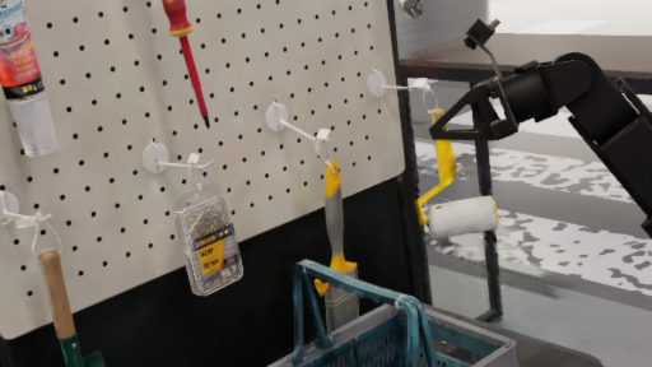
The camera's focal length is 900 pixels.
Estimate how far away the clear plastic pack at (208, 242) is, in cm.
100.8
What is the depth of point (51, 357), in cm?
102.5
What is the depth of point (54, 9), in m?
0.904
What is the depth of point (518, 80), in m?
1.058
